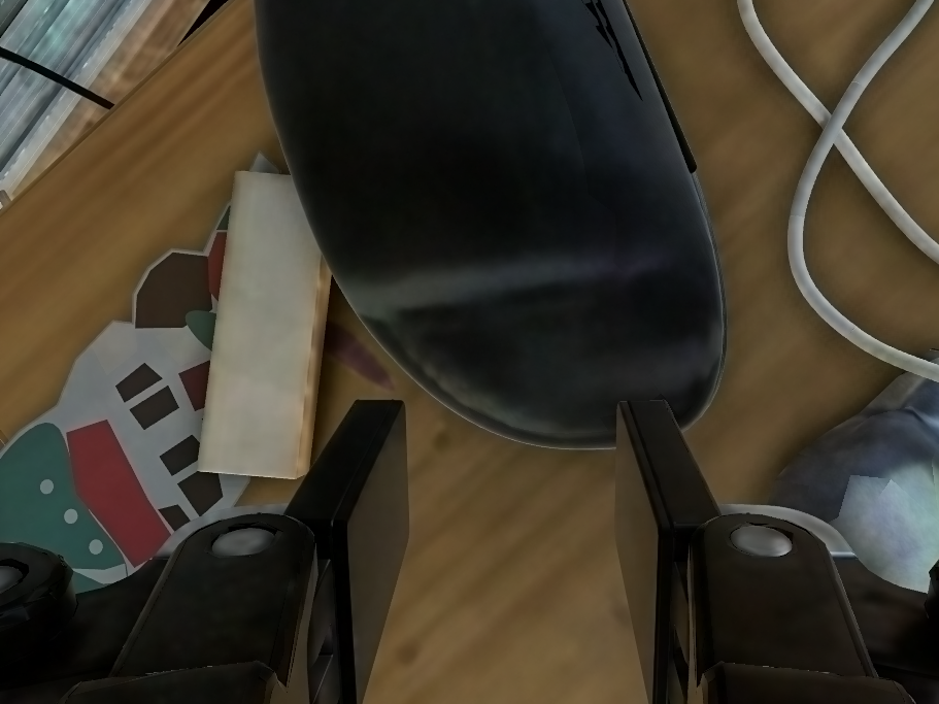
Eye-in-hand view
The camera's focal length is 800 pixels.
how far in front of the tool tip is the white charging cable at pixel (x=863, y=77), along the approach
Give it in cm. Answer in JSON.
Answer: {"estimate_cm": 9.9}
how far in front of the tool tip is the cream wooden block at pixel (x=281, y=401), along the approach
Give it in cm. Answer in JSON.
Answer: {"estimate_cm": 7.9}
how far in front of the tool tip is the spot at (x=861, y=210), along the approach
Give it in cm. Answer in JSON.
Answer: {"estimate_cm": 9.6}
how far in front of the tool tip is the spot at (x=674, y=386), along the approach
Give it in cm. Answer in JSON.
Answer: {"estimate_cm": 4.0}
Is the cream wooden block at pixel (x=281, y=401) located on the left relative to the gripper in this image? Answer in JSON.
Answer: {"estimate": true}
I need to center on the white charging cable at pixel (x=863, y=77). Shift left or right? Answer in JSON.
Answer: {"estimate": "right"}
